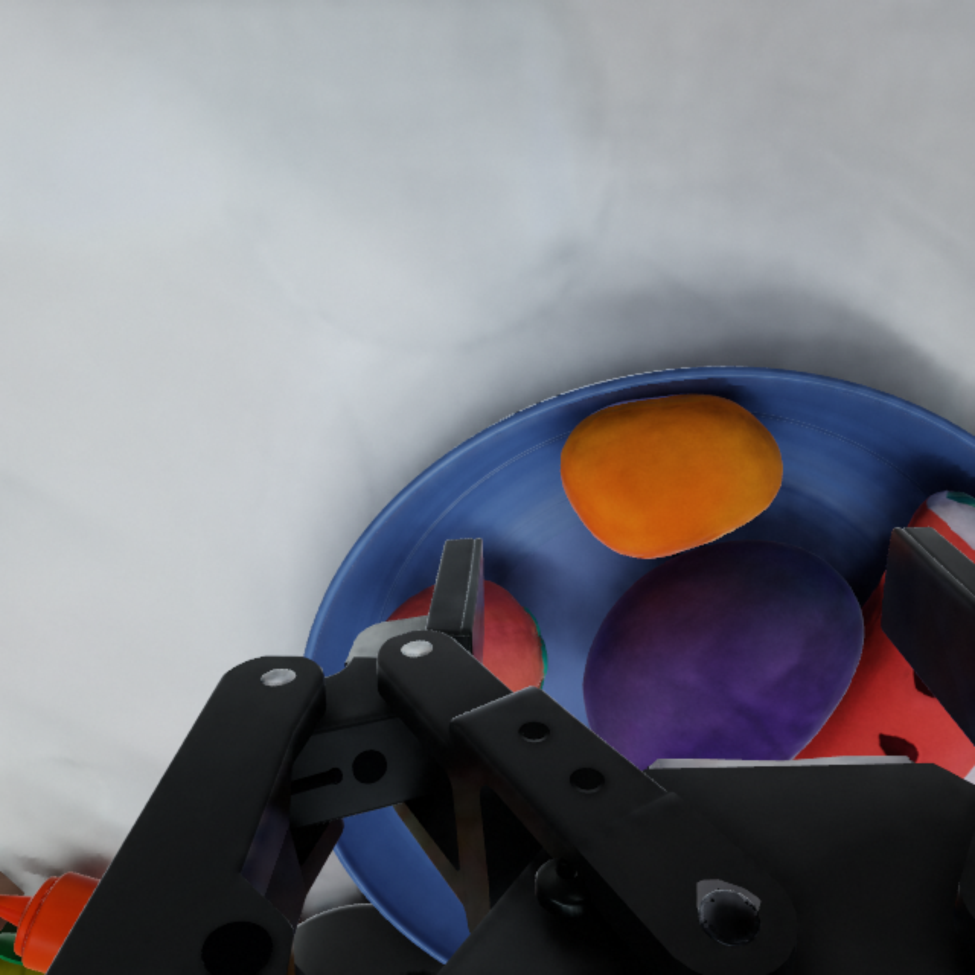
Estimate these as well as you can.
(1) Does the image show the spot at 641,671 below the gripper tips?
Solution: yes
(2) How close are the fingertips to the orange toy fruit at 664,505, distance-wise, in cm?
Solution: around 4.6 cm
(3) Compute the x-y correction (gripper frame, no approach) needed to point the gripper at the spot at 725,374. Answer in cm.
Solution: right 2.0 cm / up 2.2 cm
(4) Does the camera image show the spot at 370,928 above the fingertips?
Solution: no
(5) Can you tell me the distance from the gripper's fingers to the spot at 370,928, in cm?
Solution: around 23.7 cm
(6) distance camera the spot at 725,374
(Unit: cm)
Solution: around 21.5 cm
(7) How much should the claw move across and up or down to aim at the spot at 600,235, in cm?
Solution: left 1.0 cm / up 5.3 cm
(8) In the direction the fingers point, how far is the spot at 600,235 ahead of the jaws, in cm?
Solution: around 10.1 cm
